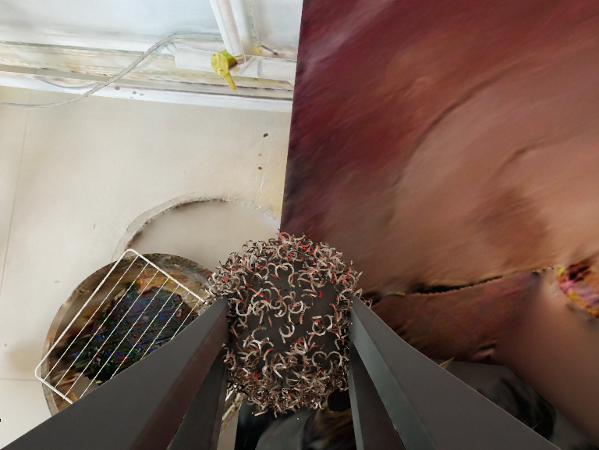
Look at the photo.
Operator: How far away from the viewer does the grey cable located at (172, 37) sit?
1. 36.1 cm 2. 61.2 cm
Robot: 2.
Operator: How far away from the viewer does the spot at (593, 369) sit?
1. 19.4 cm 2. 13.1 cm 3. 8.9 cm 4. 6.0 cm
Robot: 1.
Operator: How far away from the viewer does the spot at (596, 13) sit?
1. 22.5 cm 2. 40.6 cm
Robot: 1.
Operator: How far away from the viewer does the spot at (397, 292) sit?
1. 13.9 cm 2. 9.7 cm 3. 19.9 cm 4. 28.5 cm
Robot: 3.
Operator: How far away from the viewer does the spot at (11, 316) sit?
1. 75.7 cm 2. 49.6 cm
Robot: 1.
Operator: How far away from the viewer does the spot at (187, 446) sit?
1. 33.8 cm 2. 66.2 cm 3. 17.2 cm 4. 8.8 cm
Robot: 4.
